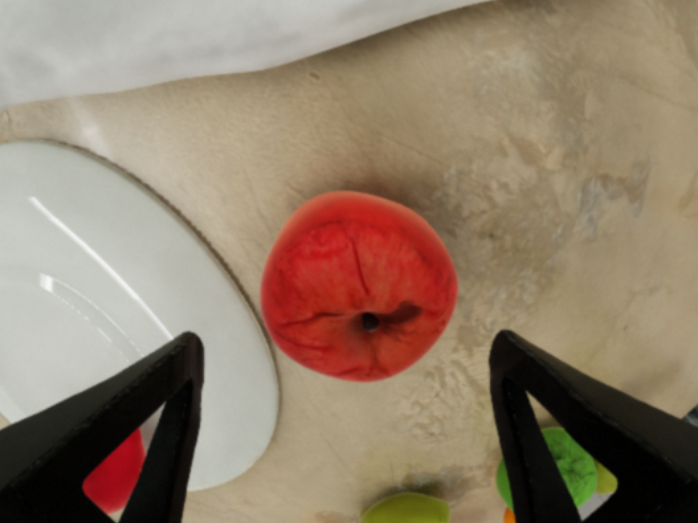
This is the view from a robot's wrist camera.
What depth does the camera see the spot at (306,383) at?
a) 17.0 centimetres
b) 10.9 centimetres
a
I need the depth offset of the spot at (604,485) relative to the red apple at (359,299), please.
a) 9.0 centimetres
b) 14.7 centimetres
a
Which is nearer to us in this shot, the spot at (201,350) or the spot at (82,72)?
a) the spot at (201,350)
b) the spot at (82,72)
b
Determine the additional camera distance of the spot at (600,114) over the spot at (213,48).
a) 3.2 centimetres
b) 13.9 centimetres
c) 8.5 centimetres
d) 5.2 centimetres
d
Please give distance of the red apple at (359,299) from the spot at (604,485).
a) 25.6 centimetres
b) 13.0 centimetres
c) 50.3 centimetres
a
